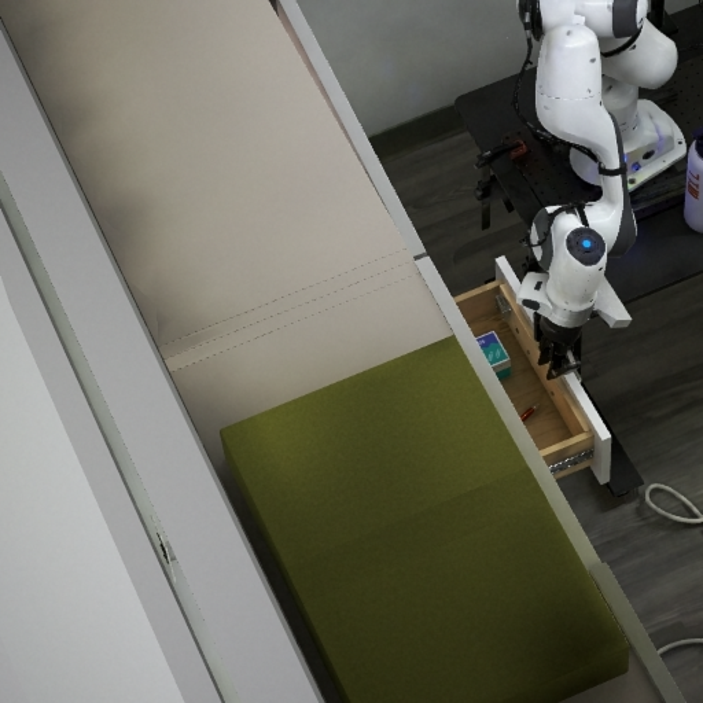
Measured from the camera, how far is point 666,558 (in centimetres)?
509.0

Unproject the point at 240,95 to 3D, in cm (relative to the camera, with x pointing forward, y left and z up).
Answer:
(293.9, 13.4, 31.0)

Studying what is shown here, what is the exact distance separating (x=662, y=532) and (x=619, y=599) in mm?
2628

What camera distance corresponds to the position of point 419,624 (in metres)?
2.467

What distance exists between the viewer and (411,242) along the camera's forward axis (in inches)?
110.35

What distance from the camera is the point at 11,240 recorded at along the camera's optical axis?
4.541 meters

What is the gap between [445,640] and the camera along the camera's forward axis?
8.054ft

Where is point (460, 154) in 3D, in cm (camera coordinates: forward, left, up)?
(570.9, -25.6, 46.3)

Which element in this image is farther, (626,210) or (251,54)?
(626,210)

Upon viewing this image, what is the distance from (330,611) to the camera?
2481 millimetres

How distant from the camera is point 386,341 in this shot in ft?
8.957

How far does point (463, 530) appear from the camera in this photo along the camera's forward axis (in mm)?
2522

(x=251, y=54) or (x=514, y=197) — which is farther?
(x=514, y=197)

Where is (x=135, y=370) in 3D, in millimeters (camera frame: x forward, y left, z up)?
(3057, 272, -23)

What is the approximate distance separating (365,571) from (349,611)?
48 millimetres

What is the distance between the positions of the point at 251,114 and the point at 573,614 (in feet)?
2.613

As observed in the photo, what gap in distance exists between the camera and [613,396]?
5.316 meters

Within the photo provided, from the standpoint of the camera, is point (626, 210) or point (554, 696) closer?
point (554, 696)

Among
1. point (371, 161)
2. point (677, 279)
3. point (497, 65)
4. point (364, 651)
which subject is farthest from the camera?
point (497, 65)

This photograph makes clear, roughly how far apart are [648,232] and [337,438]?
2139 mm

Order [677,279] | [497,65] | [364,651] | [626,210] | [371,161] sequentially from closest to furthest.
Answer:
[364,651], [371,161], [626,210], [677,279], [497,65]

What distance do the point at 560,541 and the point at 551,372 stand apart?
5.980 feet

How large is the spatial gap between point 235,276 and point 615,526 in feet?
8.163
